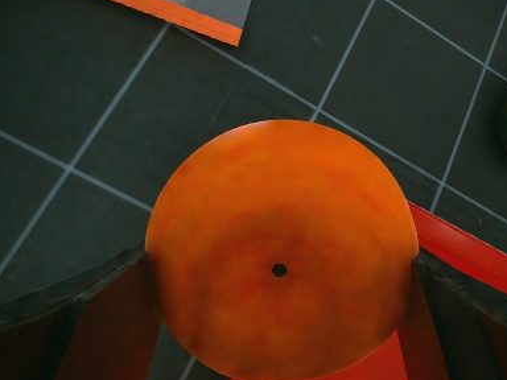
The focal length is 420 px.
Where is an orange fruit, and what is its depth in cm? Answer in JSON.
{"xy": [279, 231], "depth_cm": 11.3}
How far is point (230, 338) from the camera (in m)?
0.122
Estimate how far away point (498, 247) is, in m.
0.306
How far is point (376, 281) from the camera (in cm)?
11.4
